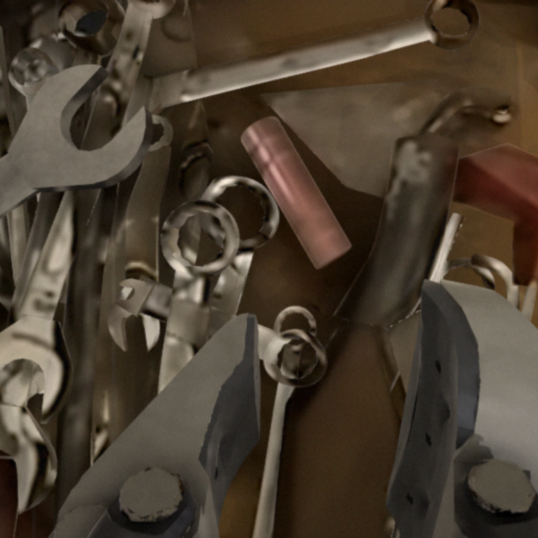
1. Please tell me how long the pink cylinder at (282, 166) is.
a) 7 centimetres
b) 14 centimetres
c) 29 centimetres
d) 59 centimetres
a
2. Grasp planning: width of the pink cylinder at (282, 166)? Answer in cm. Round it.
2 centimetres
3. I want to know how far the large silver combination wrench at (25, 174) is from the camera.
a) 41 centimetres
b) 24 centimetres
b
